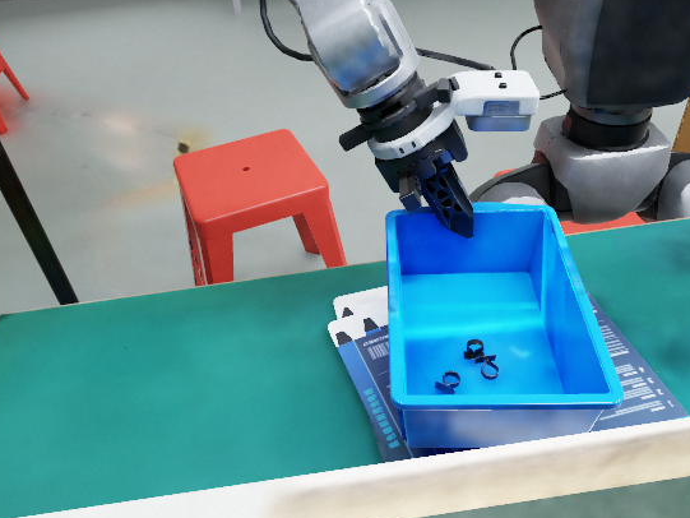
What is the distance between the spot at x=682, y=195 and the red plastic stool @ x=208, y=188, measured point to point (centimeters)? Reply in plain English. Straight line: 87.0 centimetres.
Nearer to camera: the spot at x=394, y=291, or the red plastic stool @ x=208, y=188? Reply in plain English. The closer one is the spot at x=394, y=291.
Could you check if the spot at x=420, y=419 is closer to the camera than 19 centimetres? Nope.
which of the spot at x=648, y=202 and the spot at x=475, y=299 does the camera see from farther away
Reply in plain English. The spot at x=648, y=202, by depth.
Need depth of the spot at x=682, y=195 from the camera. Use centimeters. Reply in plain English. The depth is 69.0 centimetres.
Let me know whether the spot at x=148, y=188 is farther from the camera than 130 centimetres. Yep.
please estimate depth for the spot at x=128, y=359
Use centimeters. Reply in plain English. The depth is 51.0 centimetres.
